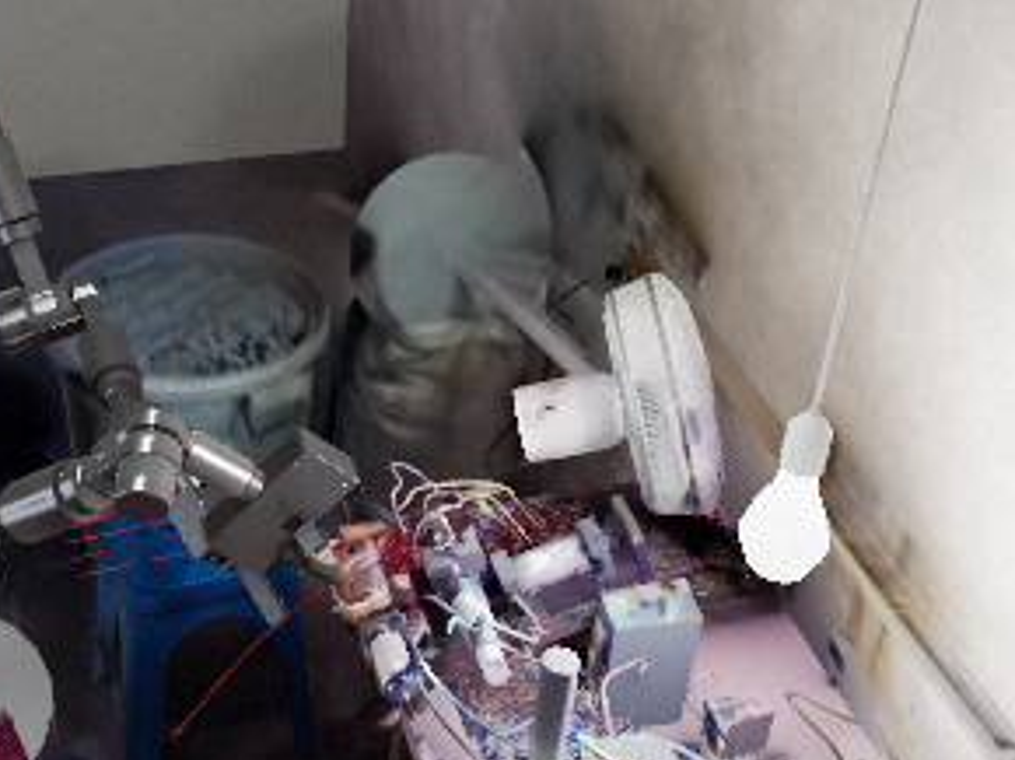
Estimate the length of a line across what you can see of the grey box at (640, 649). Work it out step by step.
Real span ≈ 12.4 cm
Edge pixels: (591, 641), (692, 658)
Span in pixels = √((692 − 591)² + (658 − 641)²) = 102 px
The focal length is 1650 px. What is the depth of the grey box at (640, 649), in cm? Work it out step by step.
Distance = focal length × real span ÷ span in pixels = 1650 × 12.4 ÷ 102 = 200.6 cm
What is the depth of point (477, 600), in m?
1.921
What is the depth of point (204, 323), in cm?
309.9
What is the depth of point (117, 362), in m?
2.235
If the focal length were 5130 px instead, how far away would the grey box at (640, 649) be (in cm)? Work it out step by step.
Distance = focal length × real span ÷ span in pixels = 5130 × 12.4 ÷ 102 = 623.6 cm
